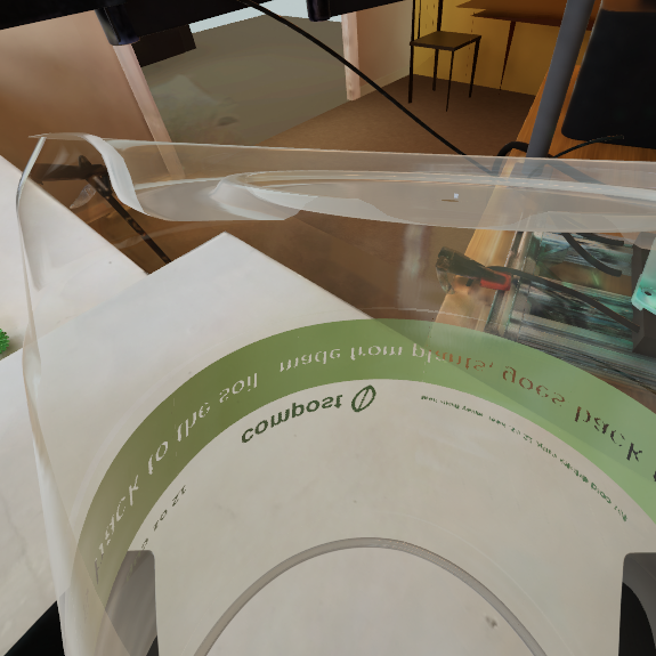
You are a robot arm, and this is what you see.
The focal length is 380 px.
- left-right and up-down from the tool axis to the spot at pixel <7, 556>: Left by 14.3 cm, down by 5.7 cm
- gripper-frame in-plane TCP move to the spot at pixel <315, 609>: Left by 1.9 cm, down by 6.3 cm
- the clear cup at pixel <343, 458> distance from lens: 8.9 cm
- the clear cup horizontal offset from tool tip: Left by 0.8 cm
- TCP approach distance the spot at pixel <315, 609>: 6.2 cm
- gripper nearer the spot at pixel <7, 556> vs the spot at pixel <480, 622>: The spot at pixel <480, 622>
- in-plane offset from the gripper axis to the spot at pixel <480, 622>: Right by 3.7 cm, down by 6.3 cm
